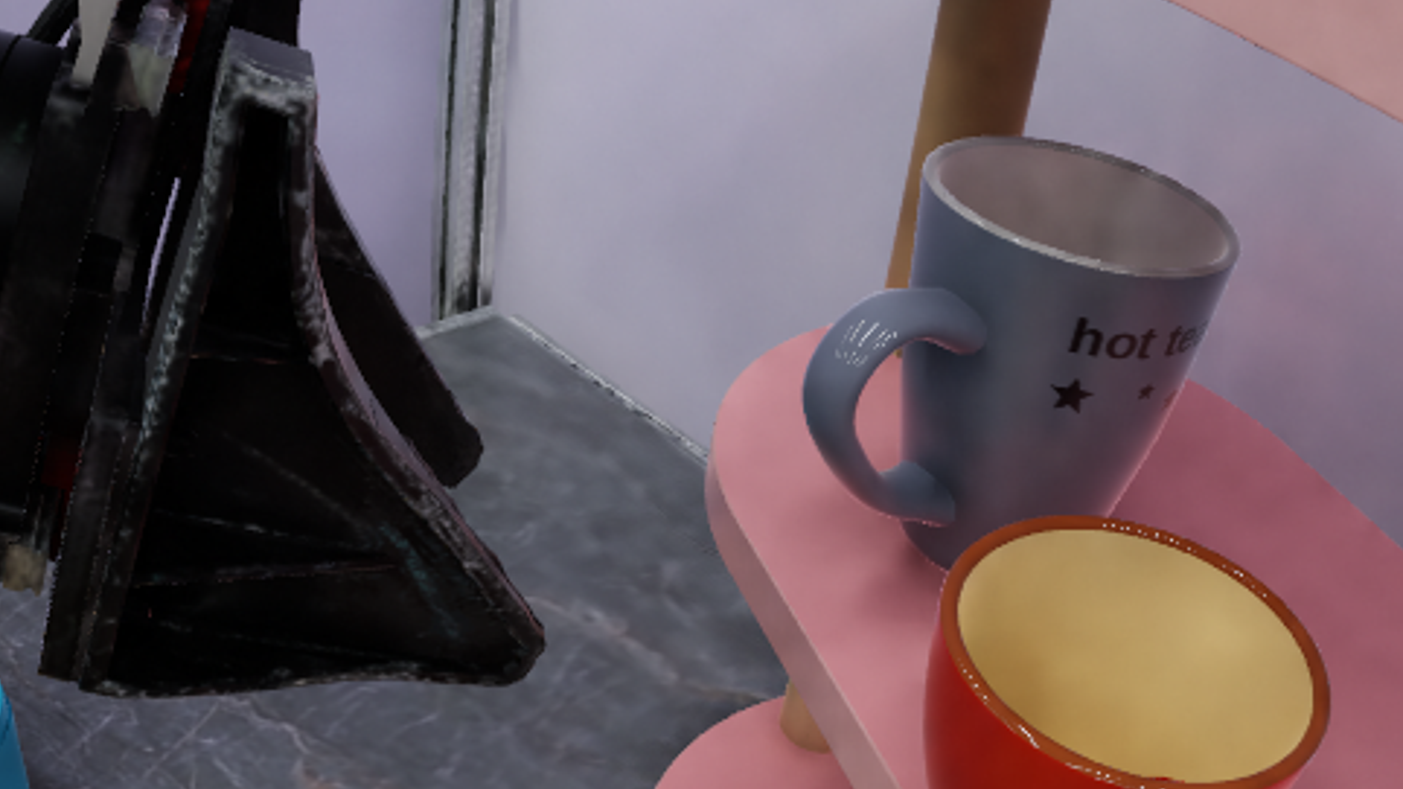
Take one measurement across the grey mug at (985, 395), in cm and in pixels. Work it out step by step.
Real size ≈ 10.1 cm
Opposite edges: (905, 532), (1123, 159)
Size in pixels = √((1123 − 905)² + (532 − 159)²) = 432 px
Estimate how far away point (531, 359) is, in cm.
73.8
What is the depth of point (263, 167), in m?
0.17
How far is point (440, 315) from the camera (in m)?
0.83
